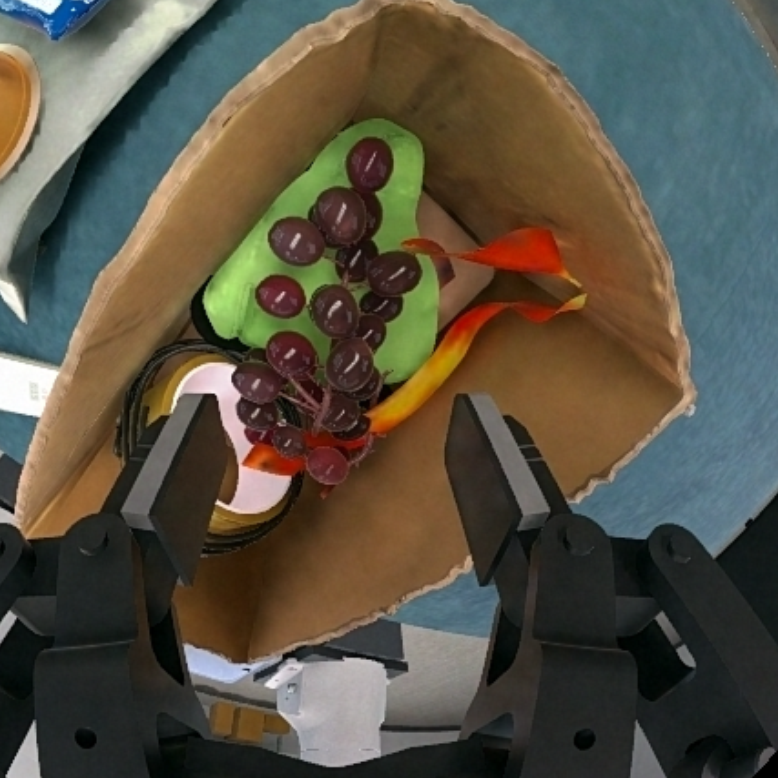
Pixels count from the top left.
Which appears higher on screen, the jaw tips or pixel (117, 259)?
pixel (117, 259)

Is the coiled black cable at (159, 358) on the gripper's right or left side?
left

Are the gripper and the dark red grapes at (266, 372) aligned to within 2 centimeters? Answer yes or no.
no

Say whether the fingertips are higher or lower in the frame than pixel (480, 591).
higher

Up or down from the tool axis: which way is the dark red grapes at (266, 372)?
down

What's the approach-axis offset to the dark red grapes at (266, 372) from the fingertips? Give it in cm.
7.9 centimeters

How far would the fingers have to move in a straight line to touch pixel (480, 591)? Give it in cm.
43.1 centimeters

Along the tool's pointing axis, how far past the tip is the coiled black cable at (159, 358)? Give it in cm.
9.8 centimeters

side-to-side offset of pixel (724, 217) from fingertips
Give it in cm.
30.3 centimeters right

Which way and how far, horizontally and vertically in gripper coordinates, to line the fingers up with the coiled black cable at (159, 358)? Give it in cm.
8.9 centimeters left, then 3.4 centimeters down

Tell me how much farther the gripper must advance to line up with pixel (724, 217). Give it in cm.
15.9 centimeters

